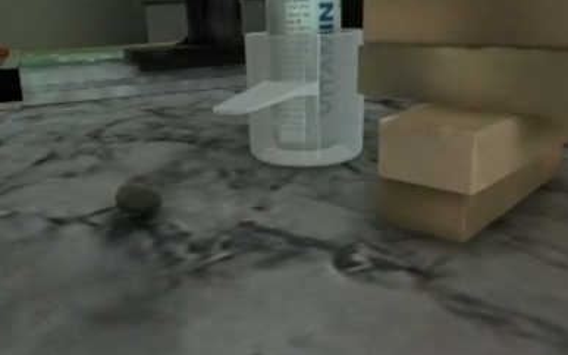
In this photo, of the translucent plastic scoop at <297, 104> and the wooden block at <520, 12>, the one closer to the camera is the wooden block.
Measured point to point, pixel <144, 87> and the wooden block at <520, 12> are 51.3cm apart.
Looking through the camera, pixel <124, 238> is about 14.6cm away.
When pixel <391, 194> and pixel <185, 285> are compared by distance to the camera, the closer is pixel <185, 285>.
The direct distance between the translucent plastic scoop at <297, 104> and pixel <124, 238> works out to 8.1cm.
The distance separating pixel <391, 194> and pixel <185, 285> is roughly 6.0cm.
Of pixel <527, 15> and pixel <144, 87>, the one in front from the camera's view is pixel <527, 15>.
